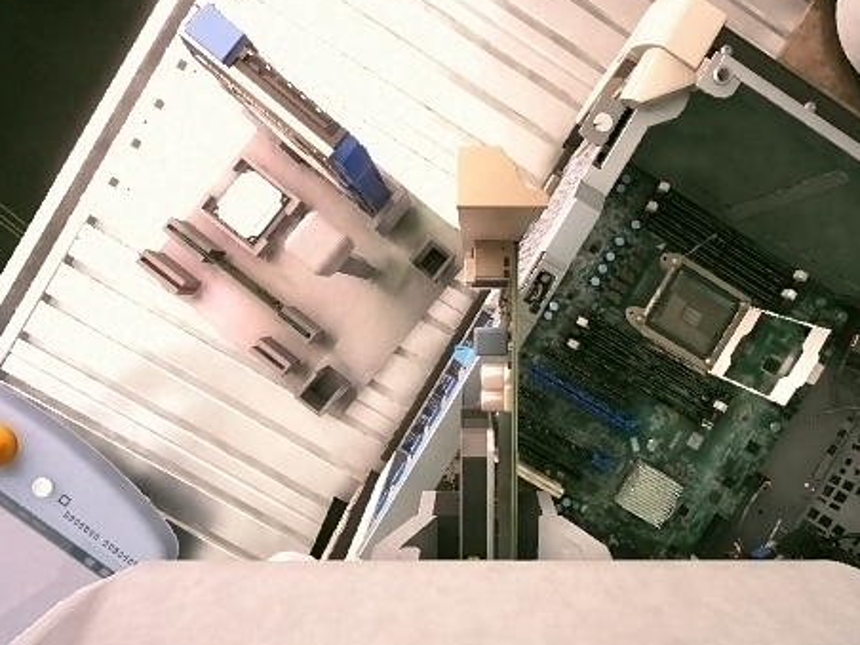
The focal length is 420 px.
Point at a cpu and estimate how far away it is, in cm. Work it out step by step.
Pixel: (242, 210)
Endpoints: (232, 229), (270, 181)
Apparent span = sqrt((270 - 232)^2 + (229 - 181)^2) = 61 px
Real span ≈ 5.2 cm
Distance from the camera = focal length * real span / apparent span = 420 * 5.2 / 61 = 35.8 cm
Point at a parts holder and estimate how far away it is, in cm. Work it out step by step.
Pixel: (368, 293)
Endpoints: (214, 180), (405, 337)
Apparent span = sqrt((405 - 214)^2 + (337 - 180)^2) = 247 px
Real span ≈ 21.8 cm
Distance from the camera = focal length * real span / apparent span = 420 * 21.8 / 247 = 37.1 cm
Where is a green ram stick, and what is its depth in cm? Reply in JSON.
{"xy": [259, 293], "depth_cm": 35.1}
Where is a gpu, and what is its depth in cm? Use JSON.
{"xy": [497, 193], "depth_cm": 8.5}
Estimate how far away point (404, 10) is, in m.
0.373
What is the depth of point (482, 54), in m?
0.378
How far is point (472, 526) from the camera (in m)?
0.134
